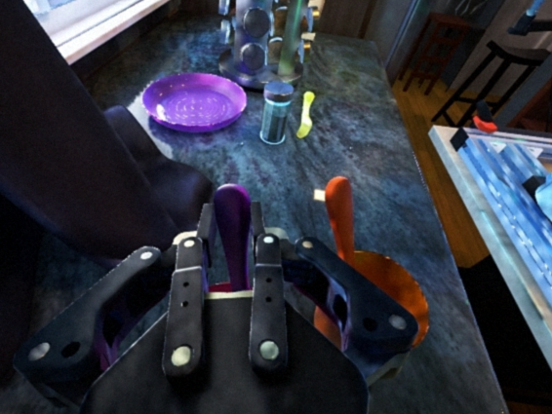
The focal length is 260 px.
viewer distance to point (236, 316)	9.5 centimetres.
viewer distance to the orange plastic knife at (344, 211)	19.9 centimetres.
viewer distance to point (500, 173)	48.0 centimetres.
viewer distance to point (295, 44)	51.3 centimetres.
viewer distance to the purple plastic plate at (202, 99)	49.7 centimetres.
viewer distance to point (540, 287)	38.5 centimetres.
